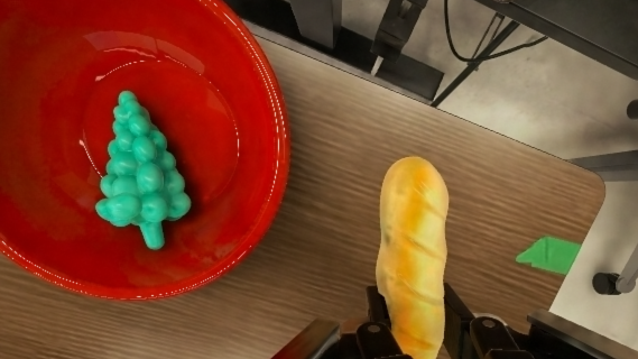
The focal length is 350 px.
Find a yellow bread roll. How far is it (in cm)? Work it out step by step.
Position in the image: (399, 273)
Opposite edges: (376, 263), (444, 266)
Span in the image = sqrt((444 - 376)^2 + (266 - 263)^2) = 68 px
Physical span ≈ 2.9 cm
Distance from the camera = focal length * physical span / span in the image = 350 * 2.9 / 68 = 14.9 cm
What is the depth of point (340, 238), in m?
0.235
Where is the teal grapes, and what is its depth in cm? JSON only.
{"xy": [139, 166], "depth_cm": 18.4}
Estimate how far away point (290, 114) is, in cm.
21.6
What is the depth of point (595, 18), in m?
0.210
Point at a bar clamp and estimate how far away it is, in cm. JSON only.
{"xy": [395, 30], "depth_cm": 23.6}
